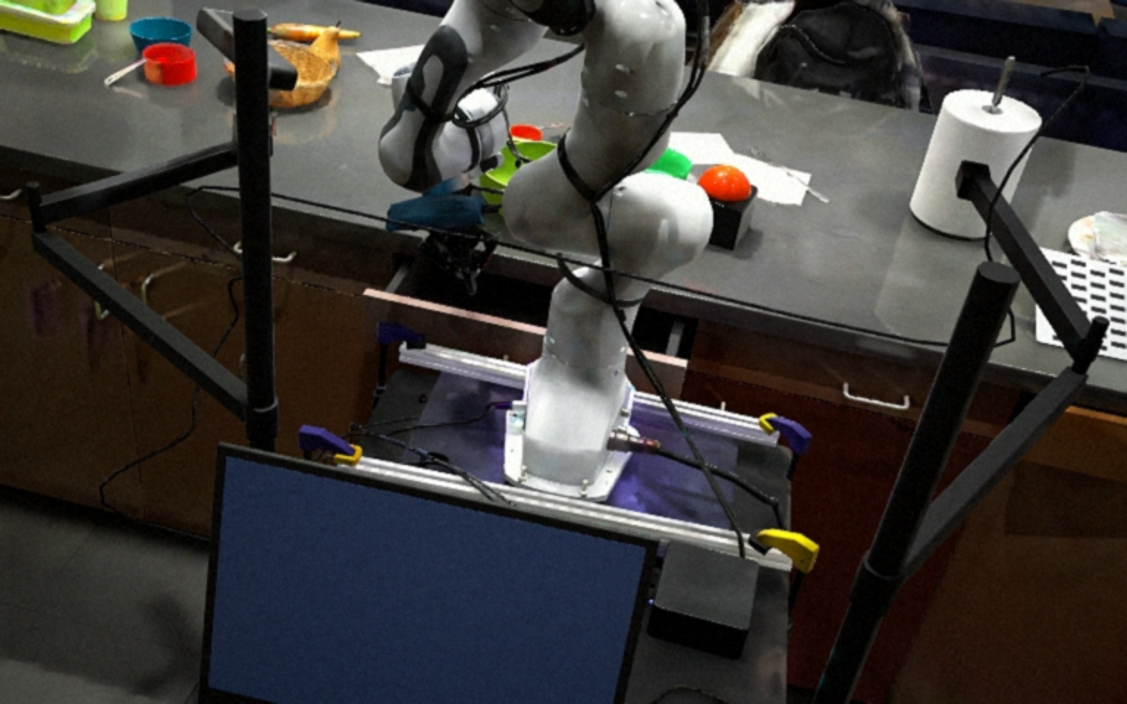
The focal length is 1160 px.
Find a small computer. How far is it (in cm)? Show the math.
Pixel: (684, 613)
Edge pixels: (690, 648), (717, 551)
Size in the image = √((717 - 690)² + (648 - 551)²) = 101 px
True size ≈ 12.4 cm
Depth = focal length × true size / size in the image = 1160 × 12.4 / 101 = 142.4 cm
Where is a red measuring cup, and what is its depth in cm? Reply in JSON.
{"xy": [170, 68], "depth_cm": 218.8}
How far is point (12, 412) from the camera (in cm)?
233.0
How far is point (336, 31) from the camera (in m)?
2.280
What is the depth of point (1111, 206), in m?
2.279
